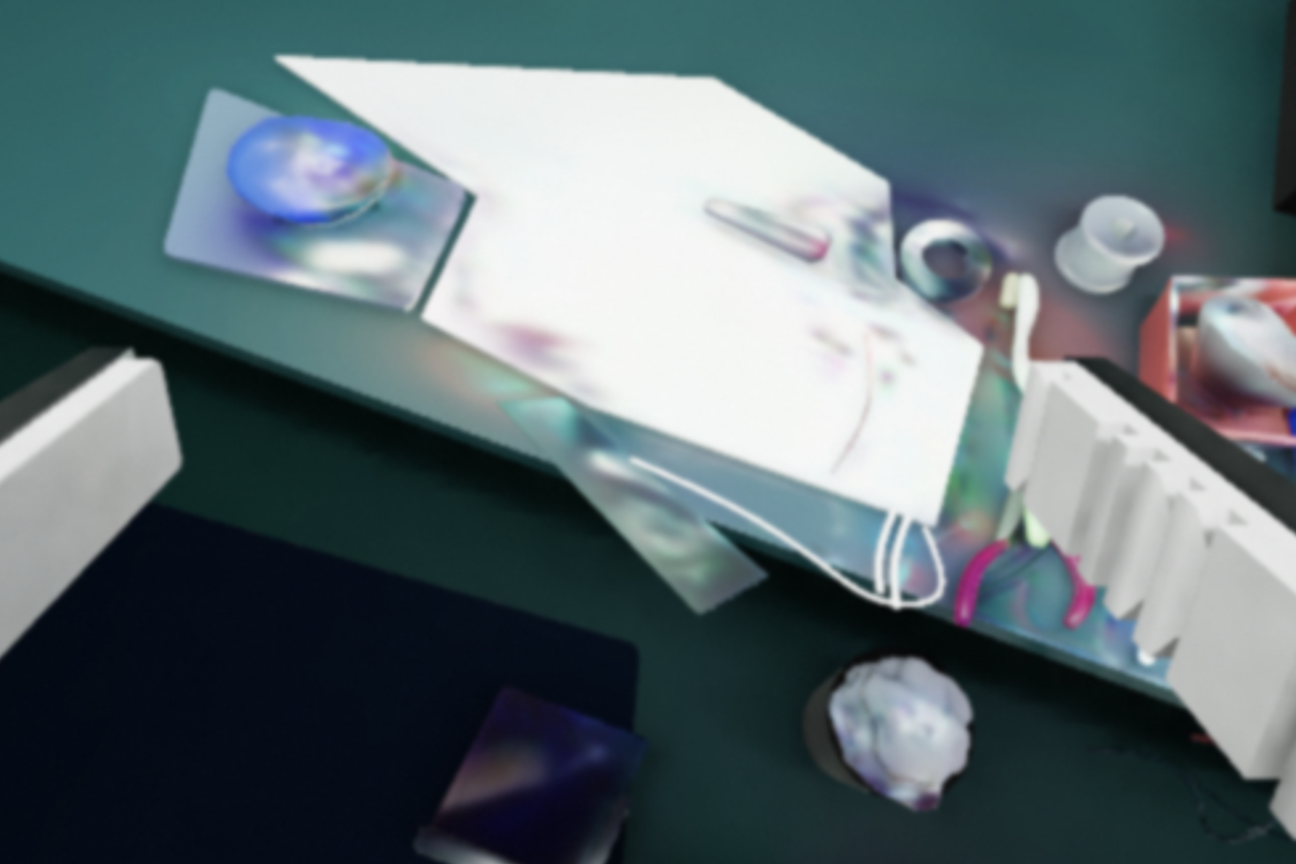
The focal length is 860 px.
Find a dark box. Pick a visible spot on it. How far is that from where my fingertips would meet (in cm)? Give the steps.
Where the fingertips would meet: pixel (598, 416), depth: about 7.9 cm
Dark box: pixel (494, 820), depth: about 107.0 cm
Forward = object depth - fingertip depth = 107.0 - 7.9 = 99.1 cm
Right of the fingertips: about -15.1 cm
Down from the fingertips: about 53.7 cm
Distance = sqrt(forward^2 + right^2 + down^2) = sqrt(99.1^2 + (-15.1)^2 + 53.7^2) = 113.7 cm
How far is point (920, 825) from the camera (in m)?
1.15
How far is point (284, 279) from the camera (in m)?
0.67
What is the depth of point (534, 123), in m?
0.74
